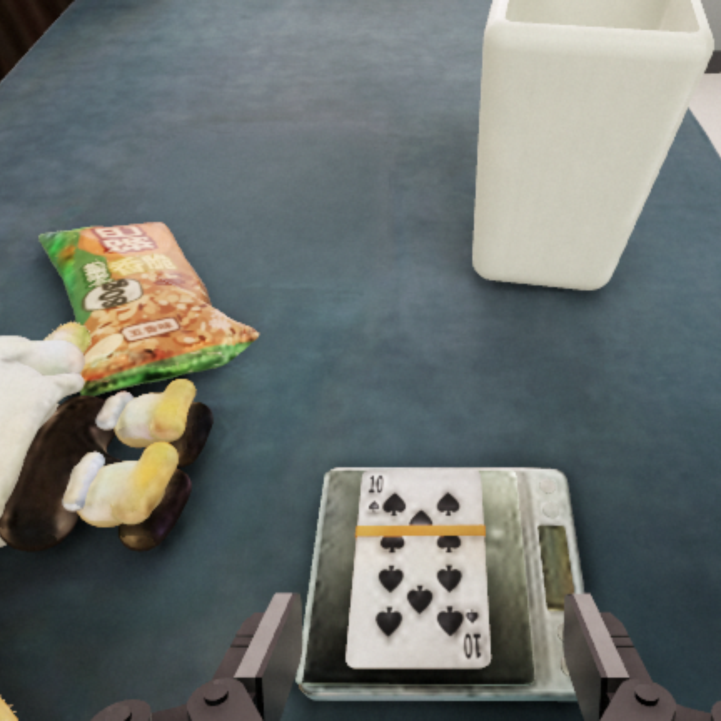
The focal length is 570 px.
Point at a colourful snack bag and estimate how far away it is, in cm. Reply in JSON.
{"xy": [129, 307], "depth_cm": 35.9}
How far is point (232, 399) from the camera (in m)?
0.344
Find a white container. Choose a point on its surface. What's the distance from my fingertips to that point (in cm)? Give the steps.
Where the fingertips would meet: pixel (433, 613), depth ≈ 17.4 cm
White container: pixel (573, 84), depth ≈ 28.2 cm
Ahead = object depth - fingertip depth = 28.2 - 17.4 = 10.8 cm
Right of the fingertips ≈ 6.9 cm
Down from the fingertips ≈ -21.5 cm
Total distance = sqrt(ahead^2 + right^2 + down^2) = sqrt(10.8^2 + 6.9^2 + (-21.5)^2) = 25.0 cm
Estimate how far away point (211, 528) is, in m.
0.294
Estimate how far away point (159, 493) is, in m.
0.269
